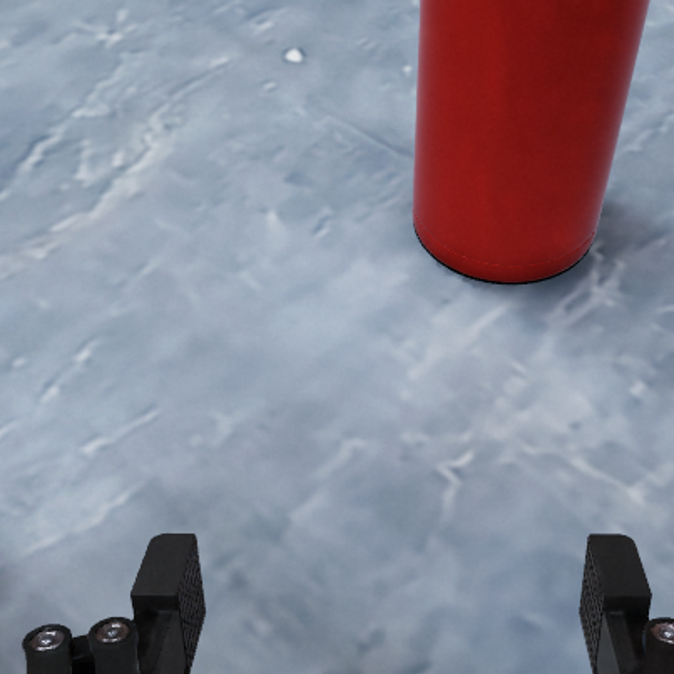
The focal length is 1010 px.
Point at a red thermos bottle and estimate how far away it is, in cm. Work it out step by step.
Location: (497, 173)
Edge pixels: (414, 136), (617, 143)
Size in the image = √((617 − 414)² + (143 − 136)²) = 203 px
True size ≈ 6.3 cm
Distance from the camera = focal length × true size / size in the image = 1010 × 6.3 / 203 = 31.3 cm
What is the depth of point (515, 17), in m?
0.26
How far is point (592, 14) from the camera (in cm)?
26.5
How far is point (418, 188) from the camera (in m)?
0.34
